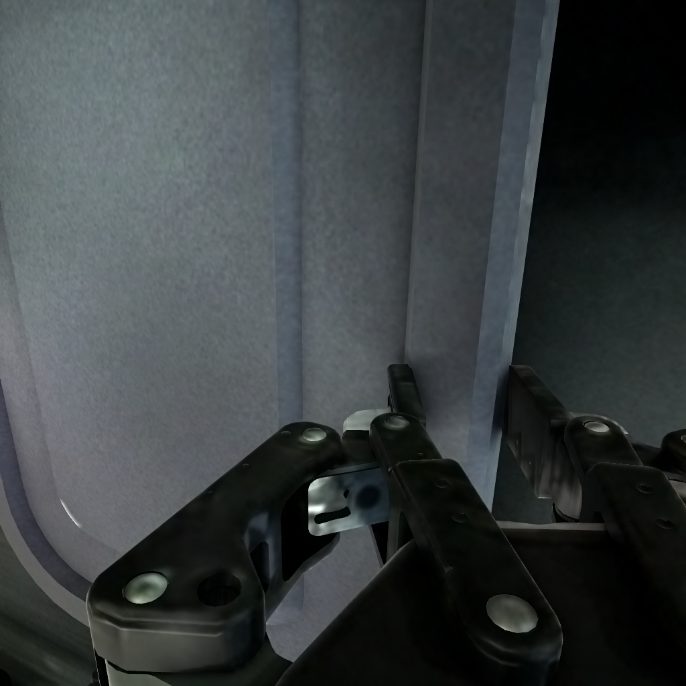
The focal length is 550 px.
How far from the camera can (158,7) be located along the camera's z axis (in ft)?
0.545

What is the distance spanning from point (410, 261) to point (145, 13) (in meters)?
0.112

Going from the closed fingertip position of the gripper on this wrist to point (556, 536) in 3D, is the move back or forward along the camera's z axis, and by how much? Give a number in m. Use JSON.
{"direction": "back", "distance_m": 0.078}

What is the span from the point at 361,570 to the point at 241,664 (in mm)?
137

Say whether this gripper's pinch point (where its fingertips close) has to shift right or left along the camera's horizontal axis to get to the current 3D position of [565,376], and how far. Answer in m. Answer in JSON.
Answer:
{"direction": "right", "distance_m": 0.065}

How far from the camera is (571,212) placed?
0.229 m

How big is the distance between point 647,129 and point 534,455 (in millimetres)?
148

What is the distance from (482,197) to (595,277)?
0.398 ft

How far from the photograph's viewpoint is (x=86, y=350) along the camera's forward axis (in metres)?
0.237

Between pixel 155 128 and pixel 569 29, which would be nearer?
pixel 155 128

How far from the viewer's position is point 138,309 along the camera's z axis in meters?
0.212

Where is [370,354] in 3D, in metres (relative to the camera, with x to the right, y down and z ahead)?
(0.008, 0.004, 0.172)

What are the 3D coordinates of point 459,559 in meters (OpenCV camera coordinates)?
(0.016, 0.029, 0.074)

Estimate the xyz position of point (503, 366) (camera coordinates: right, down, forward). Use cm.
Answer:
(4.5, 0.7, 15.3)

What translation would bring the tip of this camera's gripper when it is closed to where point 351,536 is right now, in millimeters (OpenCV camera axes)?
(-31, 55, 33)

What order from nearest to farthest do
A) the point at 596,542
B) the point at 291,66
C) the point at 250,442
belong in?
the point at 596,542, the point at 291,66, the point at 250,442

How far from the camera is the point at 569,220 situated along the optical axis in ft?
0.753

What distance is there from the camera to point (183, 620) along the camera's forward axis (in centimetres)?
7.0

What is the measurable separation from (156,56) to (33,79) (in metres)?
0.064

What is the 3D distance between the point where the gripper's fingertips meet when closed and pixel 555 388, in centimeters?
10.3

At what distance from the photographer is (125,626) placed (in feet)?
0.227

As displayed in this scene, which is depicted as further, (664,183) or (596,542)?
(664,183)

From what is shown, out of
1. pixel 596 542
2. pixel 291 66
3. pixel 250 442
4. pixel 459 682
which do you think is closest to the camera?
pixel 459 682

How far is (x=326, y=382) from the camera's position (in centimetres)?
18.4

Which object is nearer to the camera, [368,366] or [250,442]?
[368,366]

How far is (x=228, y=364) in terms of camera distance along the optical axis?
0.643 ft

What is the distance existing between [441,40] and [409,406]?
0.281 ft
